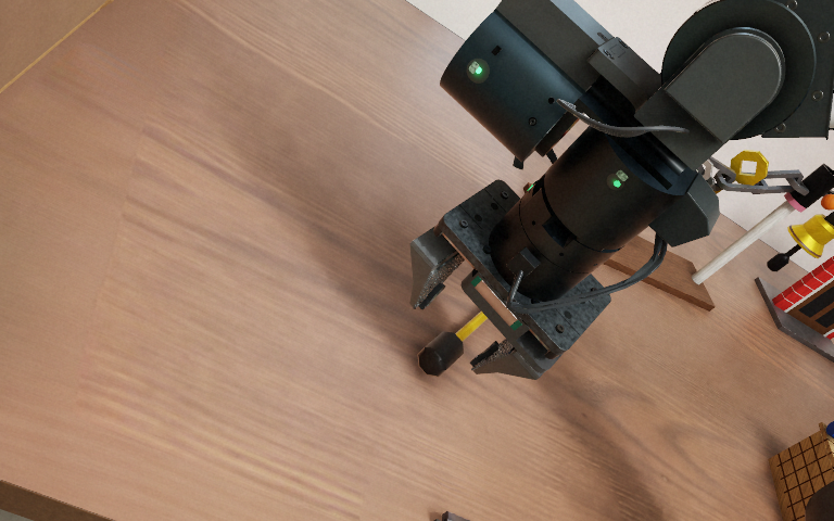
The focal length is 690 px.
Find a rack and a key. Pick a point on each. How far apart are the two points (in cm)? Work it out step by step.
Rack: pixel (673, 276), depth ~ 83.2 cm
Key: pixel (750, 155), depth ~ 72.6 cm
Gap across the image ~ 13.5 cm
Depth gap = 83.2 - 72.6 = 10.6 cm
Total distance = sqrt(gap across the image**2 + depth gap**2) = sqrt(13.5**2 + 10.6**2) = 17.2 cm
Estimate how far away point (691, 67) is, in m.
0.273
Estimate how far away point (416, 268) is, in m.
0.430
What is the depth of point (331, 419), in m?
0.421
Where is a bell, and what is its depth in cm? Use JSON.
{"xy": [805, 234], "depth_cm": 84.5}
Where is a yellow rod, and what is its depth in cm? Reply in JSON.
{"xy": [437, 350], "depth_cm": 48.1}
